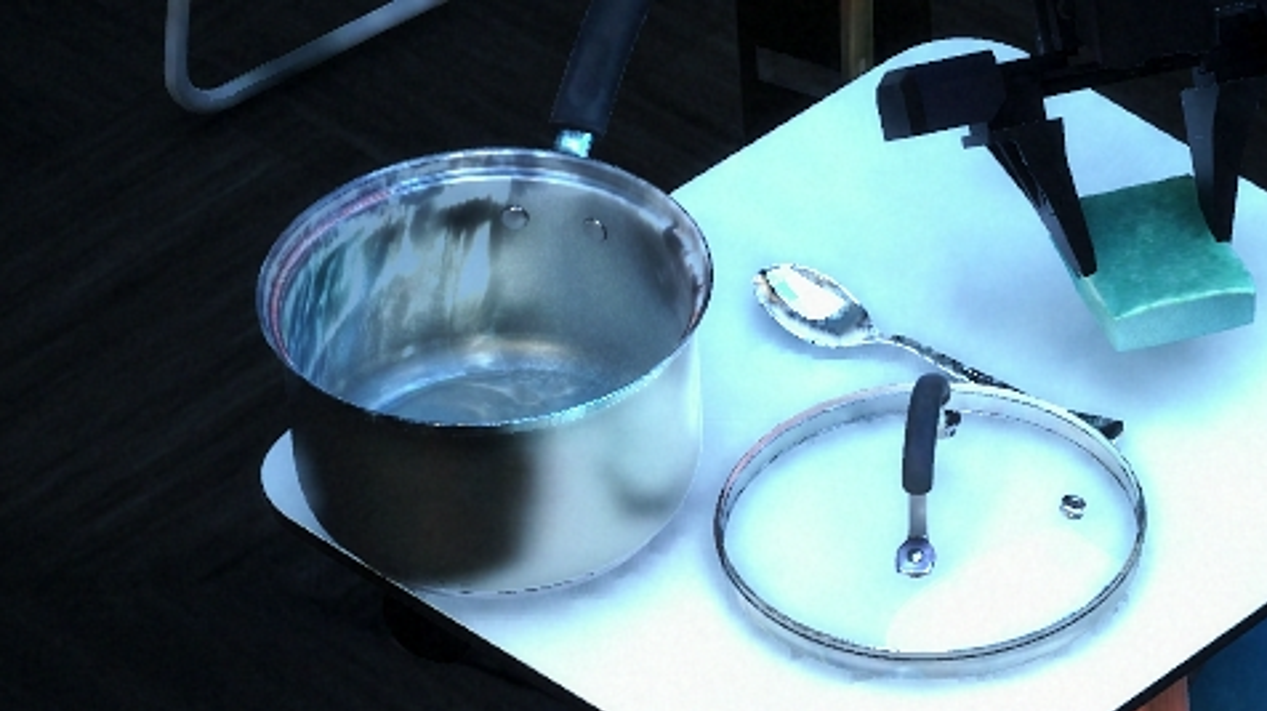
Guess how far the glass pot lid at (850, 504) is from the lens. 2.5 meters
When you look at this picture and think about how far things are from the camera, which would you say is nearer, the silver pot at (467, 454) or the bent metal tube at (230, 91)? the silver pot
